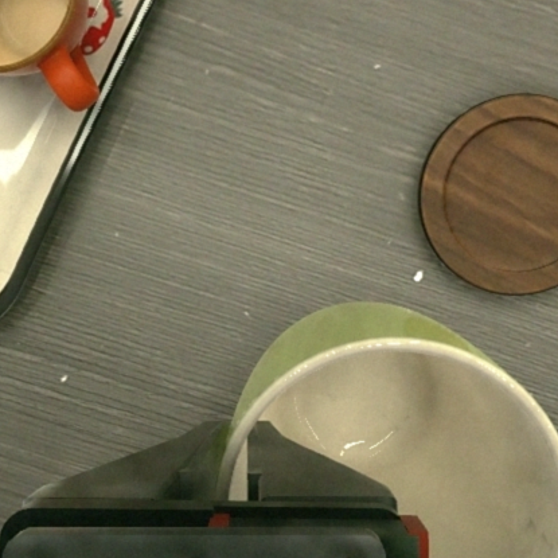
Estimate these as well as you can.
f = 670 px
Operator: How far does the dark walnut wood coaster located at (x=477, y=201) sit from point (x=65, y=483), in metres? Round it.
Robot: 0.24 meters.
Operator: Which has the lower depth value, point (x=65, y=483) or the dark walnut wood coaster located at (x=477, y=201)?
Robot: Point (x=65, y=483).
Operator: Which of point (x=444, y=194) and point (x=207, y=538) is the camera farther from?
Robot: Point (x=444, y=194).
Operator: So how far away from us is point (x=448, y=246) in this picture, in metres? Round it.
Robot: 0.30 meters.
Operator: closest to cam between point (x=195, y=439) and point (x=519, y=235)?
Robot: Point (x=195, y=439).
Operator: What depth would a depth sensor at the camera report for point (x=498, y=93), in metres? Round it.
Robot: 0.30 meters.
